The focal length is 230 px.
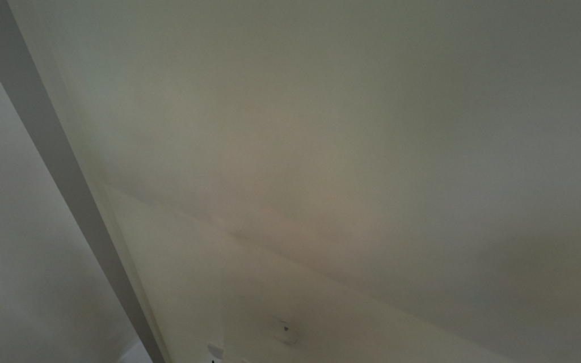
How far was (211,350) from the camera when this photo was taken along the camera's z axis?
33.3cm

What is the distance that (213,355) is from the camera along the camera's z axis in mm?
343

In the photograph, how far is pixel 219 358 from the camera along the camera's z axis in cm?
34.0

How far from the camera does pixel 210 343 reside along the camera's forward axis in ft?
1.080

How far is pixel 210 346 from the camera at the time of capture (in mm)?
327

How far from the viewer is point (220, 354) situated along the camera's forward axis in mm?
329
